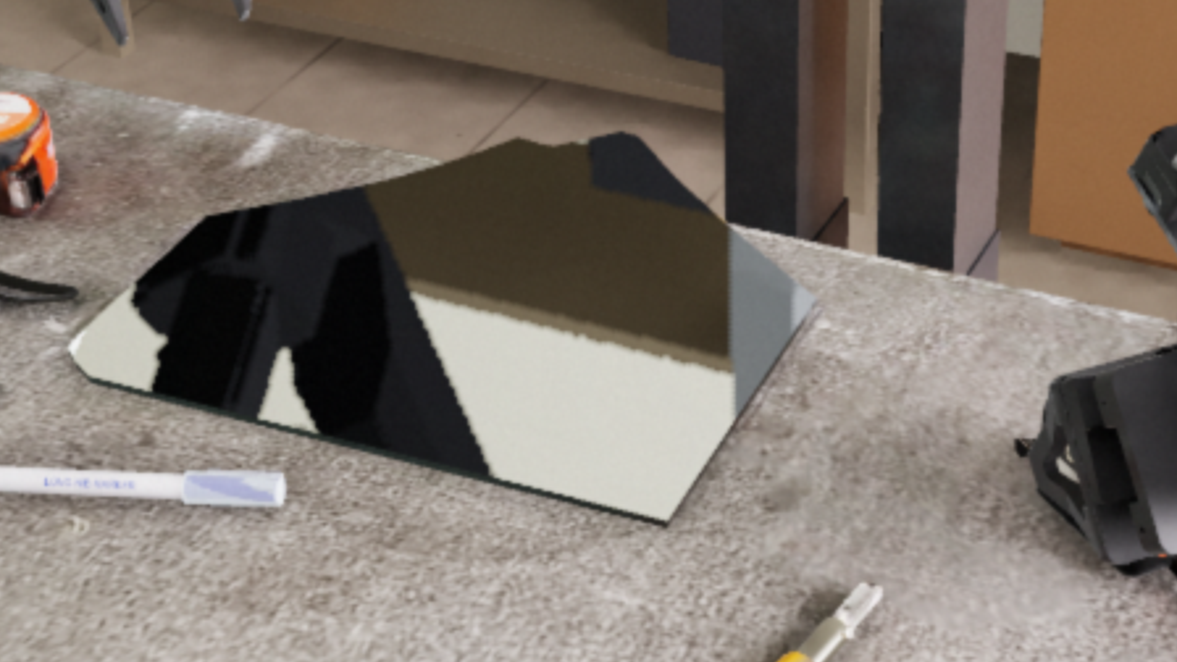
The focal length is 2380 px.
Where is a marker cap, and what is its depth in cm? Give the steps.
Pixel: (258, 492)
Endpoints: (181, 486), (283, 489)
Size in pixels = √((283 − 181)² + (489 − 486)²) = 102 px
Actual size ≈ 4.3 cm
Depth = focal length × actual size / size in pixels = 2380 × 4.3 / 102 = 100.3 cm
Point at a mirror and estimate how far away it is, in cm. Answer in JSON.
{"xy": [650, 327], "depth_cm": 106.5}
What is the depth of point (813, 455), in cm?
98.2
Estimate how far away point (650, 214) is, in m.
1.149
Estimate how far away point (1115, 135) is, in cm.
233.3
